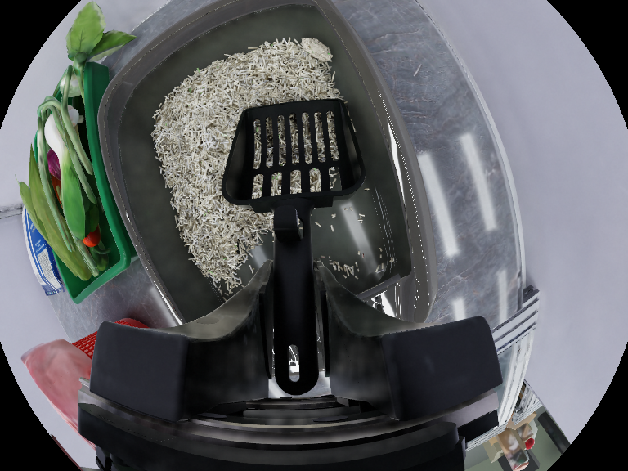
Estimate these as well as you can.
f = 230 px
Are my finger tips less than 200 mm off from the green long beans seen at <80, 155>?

No.

